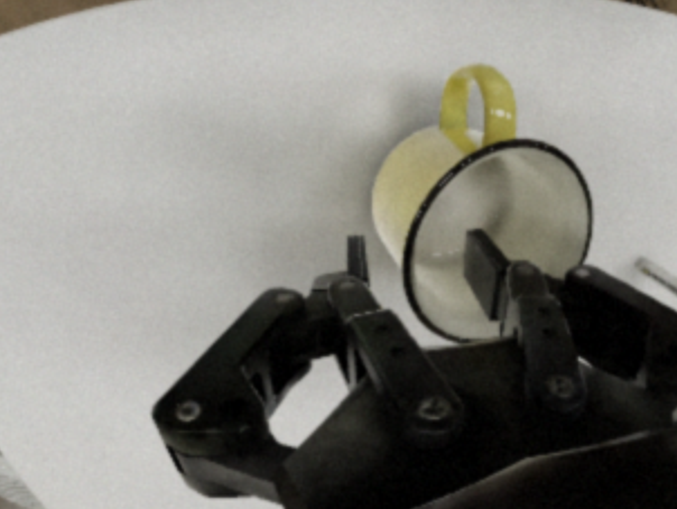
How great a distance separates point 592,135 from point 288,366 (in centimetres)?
25.6

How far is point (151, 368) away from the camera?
27.3 cm

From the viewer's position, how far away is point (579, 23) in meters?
0.208

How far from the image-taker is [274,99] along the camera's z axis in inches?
8.20

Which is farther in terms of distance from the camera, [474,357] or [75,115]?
[75,115]

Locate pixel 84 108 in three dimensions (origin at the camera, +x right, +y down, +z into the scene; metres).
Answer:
(-0.148, -0.079, 0.194)

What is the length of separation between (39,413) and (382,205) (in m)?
0.350

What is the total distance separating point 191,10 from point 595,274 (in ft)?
0.728

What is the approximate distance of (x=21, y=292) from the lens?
0.236m

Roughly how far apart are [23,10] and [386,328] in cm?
115.4

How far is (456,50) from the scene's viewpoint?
0.208m

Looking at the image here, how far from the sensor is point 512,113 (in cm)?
15.2

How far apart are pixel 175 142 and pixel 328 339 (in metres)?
0.152

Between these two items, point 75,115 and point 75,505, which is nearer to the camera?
point 75,115

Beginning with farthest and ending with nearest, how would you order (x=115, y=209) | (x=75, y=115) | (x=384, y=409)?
(x=115, y=209) > (x=75, y=115) > (x=384, y=409)

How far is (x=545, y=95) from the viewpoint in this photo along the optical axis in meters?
0.226

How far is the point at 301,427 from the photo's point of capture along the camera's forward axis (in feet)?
1.026

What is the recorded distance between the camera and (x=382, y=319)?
0.097 meters

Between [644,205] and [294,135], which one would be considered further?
[644,205]

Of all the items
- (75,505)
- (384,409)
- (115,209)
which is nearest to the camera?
(384,409)

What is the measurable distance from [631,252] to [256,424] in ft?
1.133

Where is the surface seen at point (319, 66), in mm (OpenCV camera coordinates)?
(-10, -101, 204)

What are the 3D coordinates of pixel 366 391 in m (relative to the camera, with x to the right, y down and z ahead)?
(0.006, 0.030, 0.085)
